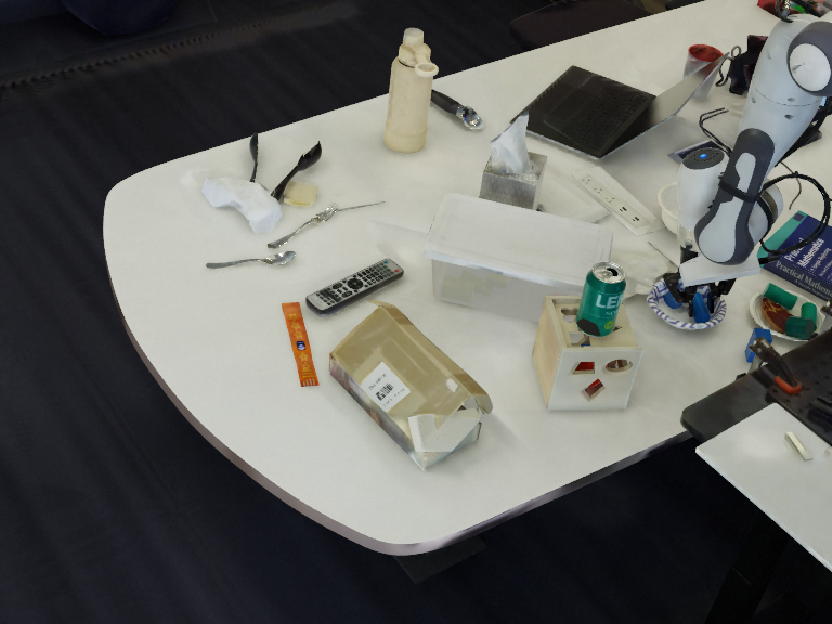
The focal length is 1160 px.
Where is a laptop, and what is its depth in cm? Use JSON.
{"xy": [593, 114], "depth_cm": 269.9}
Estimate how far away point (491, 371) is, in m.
2.038
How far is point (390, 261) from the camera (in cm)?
220.2
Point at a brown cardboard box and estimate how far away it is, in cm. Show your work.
Position in the image: (391, 388)
Edges: (353, 329), (469, 445)
Size in pixels = √((469 - 353)² + (445 - 329)²) = 164 px
Real size ≈ 27.6 cm
Distance from the camera = focal length · real size / size in pixels = 1160 · 27.6 / 164 = 195.2 cm
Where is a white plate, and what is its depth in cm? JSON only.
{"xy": [761, 322], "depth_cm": 219.8}
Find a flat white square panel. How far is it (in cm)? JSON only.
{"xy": [748, 459], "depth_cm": 172.5}
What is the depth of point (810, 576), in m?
2.717
